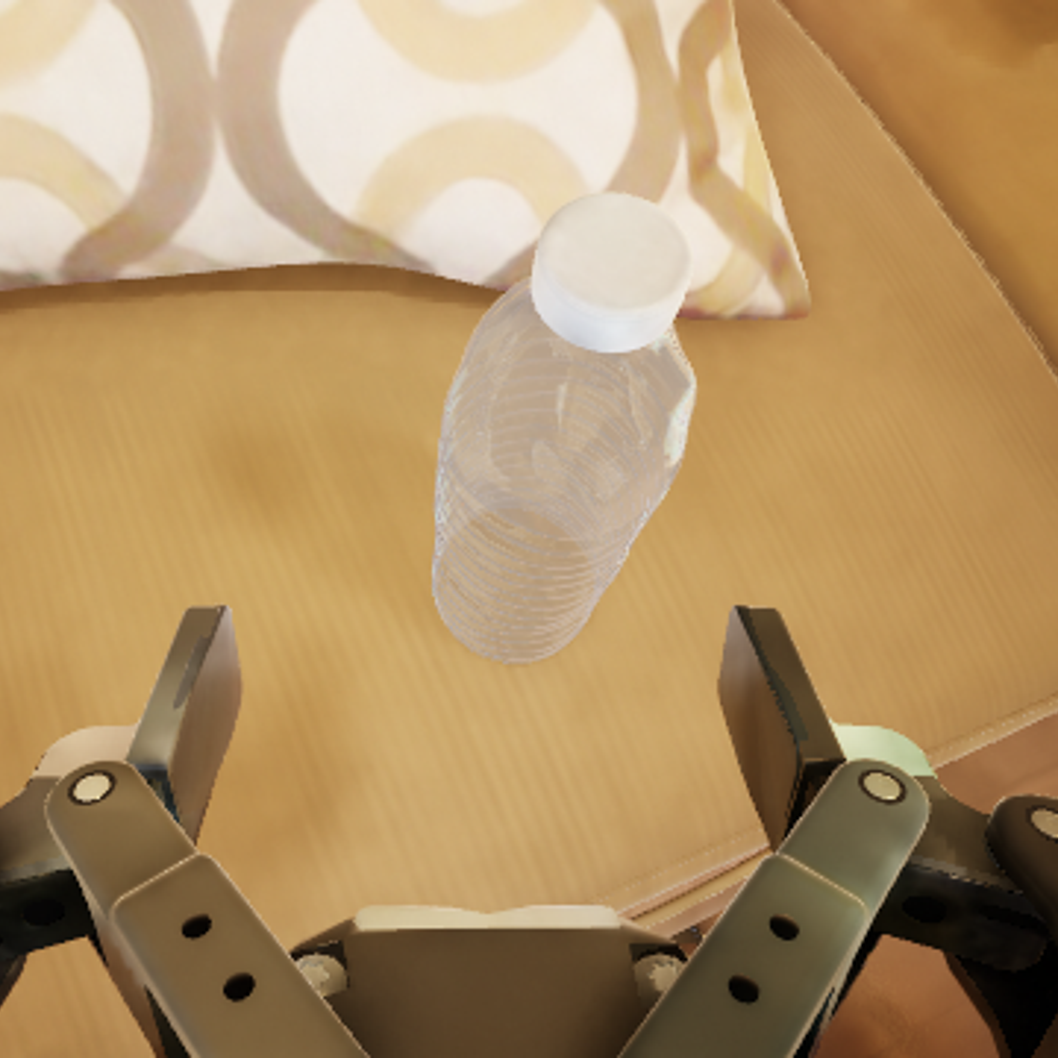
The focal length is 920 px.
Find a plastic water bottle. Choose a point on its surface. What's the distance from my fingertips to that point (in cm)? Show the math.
Where the fingertips would meet: at (481, 601), depth ≈ 17.3 cm
Plastic water bottle: at (515, 421), depth ≈ 19.7 cm
Forward = object depth − fingertip depth = 19.7 − 17.3 = 2.4 cm
Right of the fingertips ≈ 0.8 cm
Down from the fingertips ≈ -3.7 cm
Distance = √(forward² + right² + down²) = √(2.4² + 0.8² + (-3.7)²) = 4.5 cm
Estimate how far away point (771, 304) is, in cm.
38.6
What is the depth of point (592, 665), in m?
0.336
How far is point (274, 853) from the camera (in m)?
0.315
